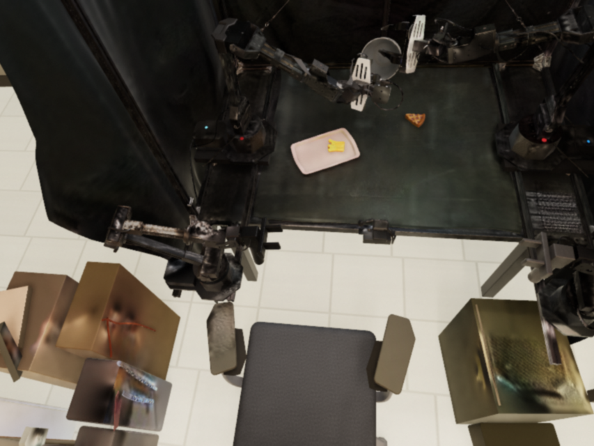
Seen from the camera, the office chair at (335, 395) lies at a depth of 134 cm.
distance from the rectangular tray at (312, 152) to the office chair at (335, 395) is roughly 83 cm
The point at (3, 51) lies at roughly 63 cm from the camera.
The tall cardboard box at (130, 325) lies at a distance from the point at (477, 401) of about 126 cm.
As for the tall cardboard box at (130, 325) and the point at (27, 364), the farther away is the tall cardboard box at (130, 325).
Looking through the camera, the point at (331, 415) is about 131 cm away.
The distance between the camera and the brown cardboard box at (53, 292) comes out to 131 cm.
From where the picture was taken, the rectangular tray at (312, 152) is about 144 cm away.
